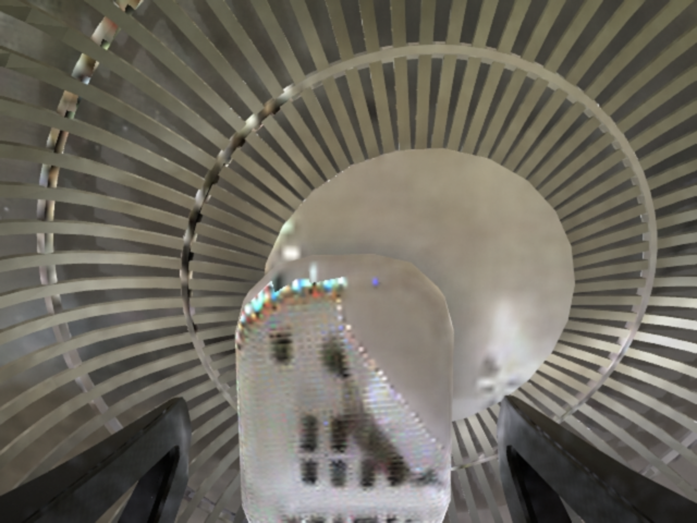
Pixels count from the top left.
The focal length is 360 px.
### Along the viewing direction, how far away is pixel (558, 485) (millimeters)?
71 mm

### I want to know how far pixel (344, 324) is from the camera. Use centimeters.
8.4 cm

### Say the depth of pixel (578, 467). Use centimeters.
6.6 cm

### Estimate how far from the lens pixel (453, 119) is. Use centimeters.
8.6 cm

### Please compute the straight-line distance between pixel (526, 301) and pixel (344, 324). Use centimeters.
5.4 cm

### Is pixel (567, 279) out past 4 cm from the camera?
Yes

